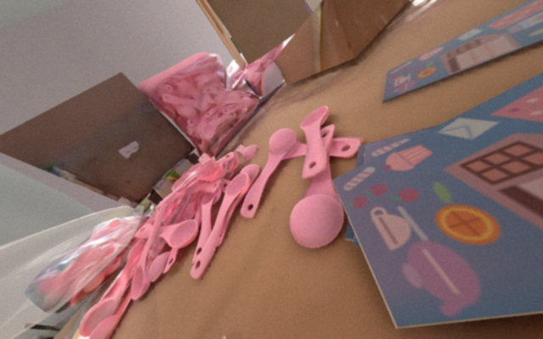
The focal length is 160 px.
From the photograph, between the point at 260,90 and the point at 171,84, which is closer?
the point at 171,84

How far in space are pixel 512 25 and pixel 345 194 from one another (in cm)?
16.3

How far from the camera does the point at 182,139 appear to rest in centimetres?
43.0

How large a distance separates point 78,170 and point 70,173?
11 mm

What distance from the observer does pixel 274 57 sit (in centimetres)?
50.1

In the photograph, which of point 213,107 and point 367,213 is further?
point 213,107

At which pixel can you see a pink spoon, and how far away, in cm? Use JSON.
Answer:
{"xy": [309, 230], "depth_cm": 9.0}

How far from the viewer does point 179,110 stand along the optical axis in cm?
40.1

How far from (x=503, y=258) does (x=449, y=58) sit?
0.513ft

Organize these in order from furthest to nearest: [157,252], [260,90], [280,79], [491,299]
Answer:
[280,79] → [260,90] → [157,252] → [491,299]

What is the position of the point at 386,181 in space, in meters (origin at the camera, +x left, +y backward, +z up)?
(-0.050, -0.069, -0.005)

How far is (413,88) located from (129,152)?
0.500 m

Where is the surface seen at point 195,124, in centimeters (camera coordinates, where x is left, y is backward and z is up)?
(19.8, -41.5, 11.8)

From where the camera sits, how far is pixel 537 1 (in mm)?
104

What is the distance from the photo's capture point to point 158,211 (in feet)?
0.715

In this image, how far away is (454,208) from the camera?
0.162ft

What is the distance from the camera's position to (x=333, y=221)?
0.286ft

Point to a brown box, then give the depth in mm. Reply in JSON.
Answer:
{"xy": [109, 160], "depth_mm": 345}

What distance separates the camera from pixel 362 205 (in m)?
0.069

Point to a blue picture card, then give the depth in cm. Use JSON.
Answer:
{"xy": [476, 52], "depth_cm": 10.9}
